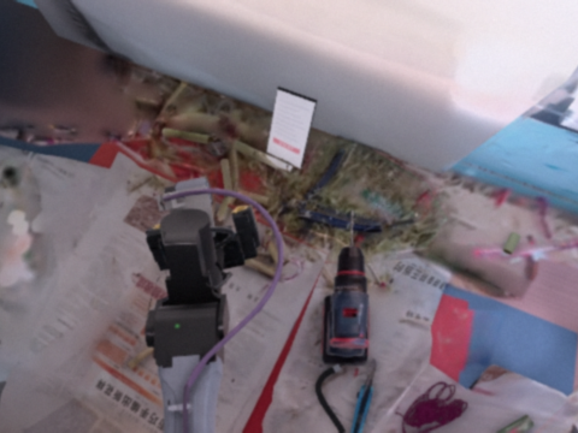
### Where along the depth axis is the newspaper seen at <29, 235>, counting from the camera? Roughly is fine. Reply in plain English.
That's 118 cm.

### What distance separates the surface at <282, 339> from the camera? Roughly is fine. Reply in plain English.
Depth: 110 cm.

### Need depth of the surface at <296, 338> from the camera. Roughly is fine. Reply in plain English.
Roughly 110 cm from the viewpoint.

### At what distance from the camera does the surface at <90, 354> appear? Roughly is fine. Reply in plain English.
I'd estimate 111 cm.

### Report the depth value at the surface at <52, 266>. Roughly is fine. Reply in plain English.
Around 116 cm.

